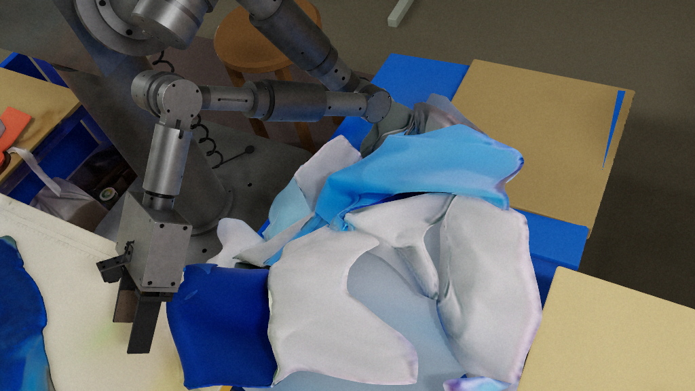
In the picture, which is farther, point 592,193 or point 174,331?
point 592,193

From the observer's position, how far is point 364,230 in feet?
2.669

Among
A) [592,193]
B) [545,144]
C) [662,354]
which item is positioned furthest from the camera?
[545,144]

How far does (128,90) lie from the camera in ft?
3.521

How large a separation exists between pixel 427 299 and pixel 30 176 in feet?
5.442

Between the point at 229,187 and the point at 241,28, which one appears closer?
the point at 229,187

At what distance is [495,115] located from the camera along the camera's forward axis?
3.904ft

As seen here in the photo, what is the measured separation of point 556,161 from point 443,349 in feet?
1.790

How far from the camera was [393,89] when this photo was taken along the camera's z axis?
1.323 meters

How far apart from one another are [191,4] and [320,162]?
0.441 metres

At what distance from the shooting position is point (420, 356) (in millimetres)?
704

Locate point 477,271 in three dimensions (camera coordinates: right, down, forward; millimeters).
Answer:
(164, 96, 706)

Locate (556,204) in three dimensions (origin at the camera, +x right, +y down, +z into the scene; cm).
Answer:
(39.0, 1.7, 103.9)

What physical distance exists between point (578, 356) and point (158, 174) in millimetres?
607

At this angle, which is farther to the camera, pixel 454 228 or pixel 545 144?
pixel 545 144

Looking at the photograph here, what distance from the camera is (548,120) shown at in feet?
3.802

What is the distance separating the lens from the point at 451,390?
0.630m

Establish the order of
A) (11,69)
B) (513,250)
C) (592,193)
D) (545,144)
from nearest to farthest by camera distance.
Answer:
(513,250)
(592,193)
(545,144)
(11,69)

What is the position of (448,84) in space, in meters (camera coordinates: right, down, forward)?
(0.234, -0.258, 1.294)

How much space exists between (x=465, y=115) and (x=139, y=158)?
71.1 centimetres

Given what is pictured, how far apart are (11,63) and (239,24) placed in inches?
29.10

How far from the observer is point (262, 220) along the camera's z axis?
1.436m

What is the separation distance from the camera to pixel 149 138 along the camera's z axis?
117.1cm
